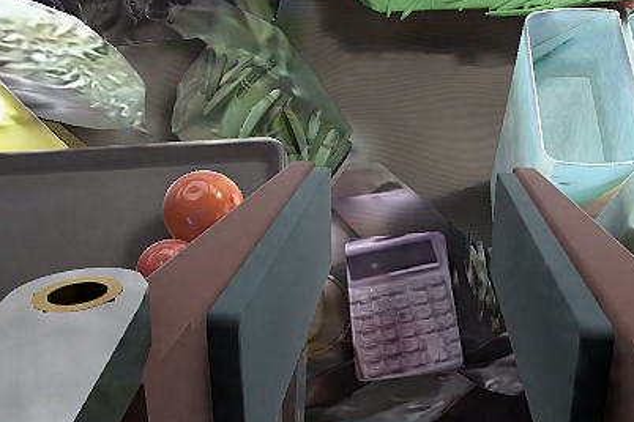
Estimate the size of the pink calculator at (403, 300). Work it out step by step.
Physical span ≈ 14.8 cm
Edges: (397, 234), (410, 376)
Span in the image = √((410 − 397)² + (376 − 234)²) = 143 px
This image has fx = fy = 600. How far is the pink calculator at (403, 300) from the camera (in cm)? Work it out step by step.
Depth = focal length × physical span / span in the image = 600 × 14.8 / 143 = 62.1 cm
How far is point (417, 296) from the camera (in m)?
0.632
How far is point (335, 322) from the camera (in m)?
0.642
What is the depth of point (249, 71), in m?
0.733
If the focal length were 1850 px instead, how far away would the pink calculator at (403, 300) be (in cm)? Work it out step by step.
Depth = focal length × physical span / span in the image = 1850 × 14.8 / 143 = 191.5 cm
